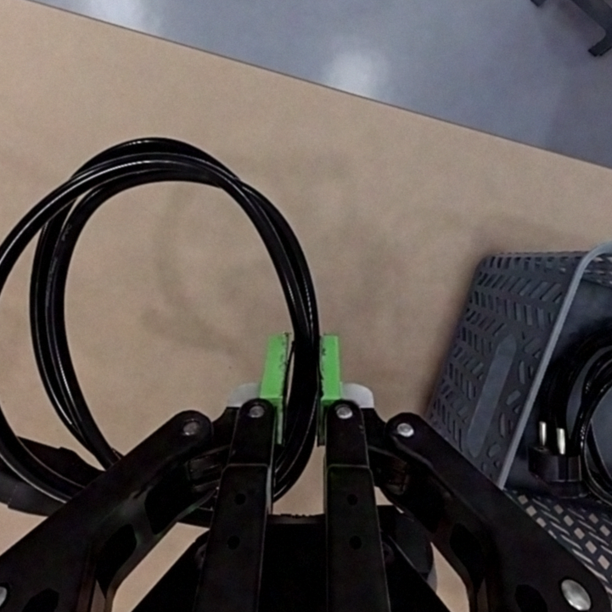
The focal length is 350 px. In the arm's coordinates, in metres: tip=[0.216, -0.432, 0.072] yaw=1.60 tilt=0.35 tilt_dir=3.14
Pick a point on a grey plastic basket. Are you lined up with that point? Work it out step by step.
Grey plastic basket: pixel (531, 290)
Going straight down, the gripper lands at: (305, 295)
Gap right in the picture ≈ 0.144 m
Gap up in the picture ≈ 0.021 m
Picture right, in the arm's axes = (cos(yaw), sin(yaw)) = (cos(1.60), sin(1.60)) = (-0.029, 1.000)
Picture up, in the arm's axes = (-sin(yaw), cos(yaw)) = (-1.000, -0.029)
Move = gap right × picture right + gap up × picture up = 0.144 × (-0.029, 1.000) + 0.021 × (-1.000, -0.029) = (-0.025, 0.143) m
Goal = tip + move = (0.216, -0.432) + (-0.025, 0.143) = (0.191, -0.289) m
Length of the move = √((-0.025)² + 0.143²) = 0.145 m
Lined up (within 0.02 m)? 0.145 ≥ 0.02, so no
